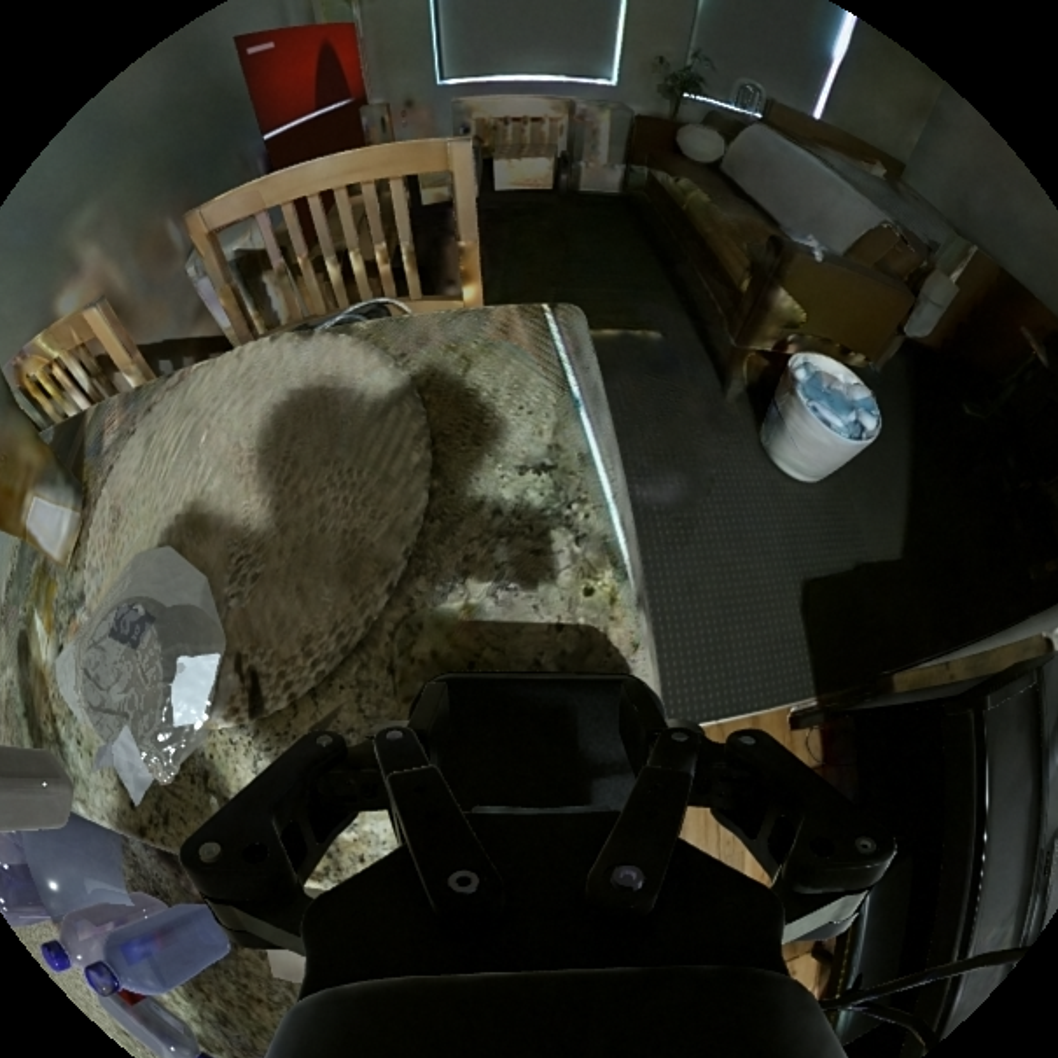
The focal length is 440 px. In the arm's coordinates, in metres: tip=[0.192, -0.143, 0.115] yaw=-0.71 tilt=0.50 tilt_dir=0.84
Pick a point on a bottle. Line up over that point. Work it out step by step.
Bottle: at (194, 925)
Spot straight below the gripper: (532, 703)
Offset right in the image ~ -0.322 m
Offset up in the image ~ -0.261 m
Image right, in the arm's axes = (cos(yaw), sin(yaw)) = (cos(-0.71), sin(-0.71)) = (0.758, -0.652)
Image up, in the arm's axes = (-sin(yaw), cos(yaw)) = (0.652, 0.758)
Move = offset right * image right + offset up * image up = -0.322 * (0.758, -0.652) + (-0.261) * (0.652, 0.758) = (-0.414, 0.012) m
Goal = tip + move = (0.192, -0.143) + (-0.414, 0.012) = (-0.222, -0.131) m
Length of the move = sqrt((-0.414)**2 + 0.012**2) = 0.414 m
Lined up already (within 0.02 m)? 0.414 >= 0.02, so no
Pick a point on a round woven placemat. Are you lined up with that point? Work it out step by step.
Round woven placemat: at (278, 438)
Spot straight below the gripper: (532, 703)
Offset right in the image ~ -0.210 m
Offset up in the image ~ 0.199 m
Image right, in the arm's axes = (cos(yaw), sin(yaw)) = (cos(-0.71), sin(-0.71)) = (0.758, -0.652)
Image up, in the arm's axes = (-sin(yaw), cos(yaw)) = (0.652, 0.758)
Move = offset right * image right + offset up * image up = -0.210 * (0.758, -0.652) + 0.199 * (0.652, 0.758) = (-0.029, 0.288) m
Goal = tip + move = (0.192, -0.143) + (-0.029, 0.288) = (0.163, 0.145) m
Length of the move = sqrt((-0.029)**2 + 0.288**2) = 0.289 m
Lined up (within 0.02 m)? 0.289 >= 0.02, so no
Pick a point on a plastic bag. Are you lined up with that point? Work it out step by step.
Plastic bag: at (142, 712)
Spot straight below the gripper: (532, 703)
Offset right in the image ~ -0.278 m
Offset up in the image ~ -0.034 m
Image right, in the arm's axes = (cos(yaw), sin(yaw)) = (cos(-0.71), sin(-0.71)) = (0.758, -0.652)
Image up, in the arm's axes = (-sin(yaw), cos(yaw)) = (0.652, 0.758)
Move = offset right * image right + offset up * image up = -0.278 * (0.758, -0.652) + (-0.034) * (0.652, 0.758) = (-0.233, 0.155) m
Goal = tip + move = (0.192, -0.143) + (-0.233, 0.155) = (-0.041, 0.012) m
Length of the move = sqrt((-0.233)**2 + 0.155**2) = 0.280 m
Lined up (within 0.02 m)? 0.280 >= 0.02, so no
